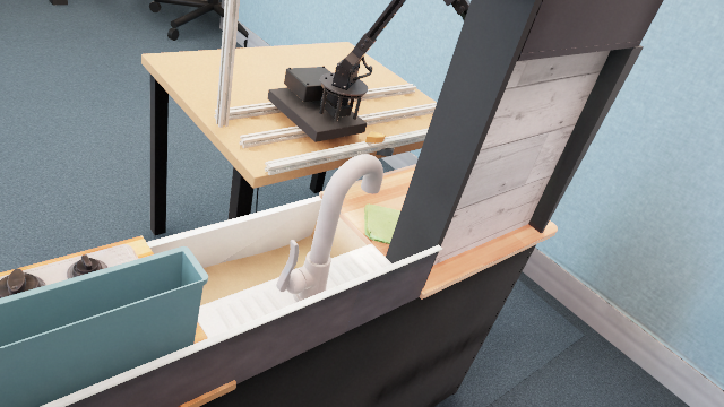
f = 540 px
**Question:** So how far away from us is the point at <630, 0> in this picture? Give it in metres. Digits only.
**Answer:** 0.763

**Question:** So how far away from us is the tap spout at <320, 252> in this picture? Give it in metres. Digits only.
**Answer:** 0.753

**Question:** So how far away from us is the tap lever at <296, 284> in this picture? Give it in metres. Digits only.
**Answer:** 0.758

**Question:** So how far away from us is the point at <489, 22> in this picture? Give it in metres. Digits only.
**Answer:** 0.666

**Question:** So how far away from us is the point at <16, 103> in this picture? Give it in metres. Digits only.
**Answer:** 2.024

